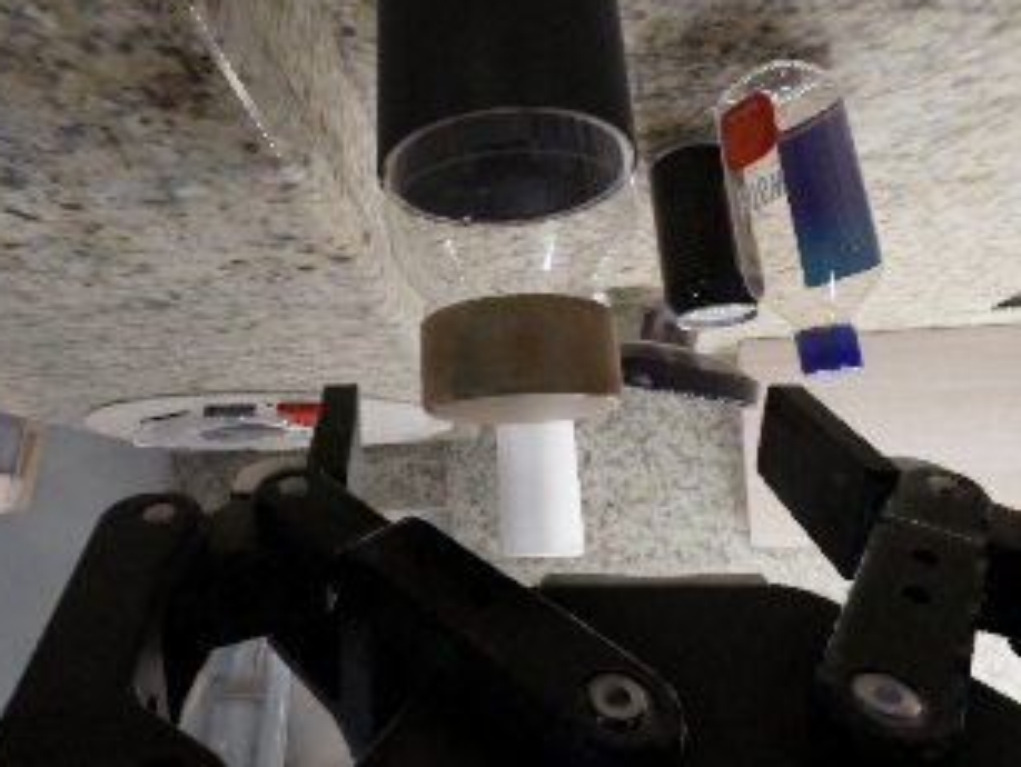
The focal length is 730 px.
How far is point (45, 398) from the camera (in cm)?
73.3
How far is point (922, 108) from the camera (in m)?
0.48
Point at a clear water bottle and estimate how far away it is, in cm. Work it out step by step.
Pixel: (829, 228)
Edge pixels: (764, 65), (827, 324)
Apparent size = sqrt((827 - 764)**2 + (324 - 65)**2) = 267 px
Actual size ~ 15.3 cm
Depth = focal length * actual size / apparent size = 730 * 15.3 / 267 = 41.8 cm
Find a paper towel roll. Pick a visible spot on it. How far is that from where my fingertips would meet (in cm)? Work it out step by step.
Where the fingertips would meet: pixel (549, 399), depth ~ 16.9 cm
Paper towel roll: pixel (525, 465), depth ~ 96.8 cm
Forward = object depth - fingertip depth = 96.8 - 16.9 = 79.9 cm
Right of the fingertips ~ 9.1 cm
Down from the fingertips ~ 21.1 cm
Distance = sqrt(forward**2 + right**2 + down**2) = sqrt(79.9**2 + 9.1**2 + 21.1**2) = 83.1 cm
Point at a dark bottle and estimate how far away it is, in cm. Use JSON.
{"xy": [502, 95], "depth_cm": 17.0}
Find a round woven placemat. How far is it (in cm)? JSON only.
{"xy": [258, 398], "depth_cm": 73.9}
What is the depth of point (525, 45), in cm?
17.5
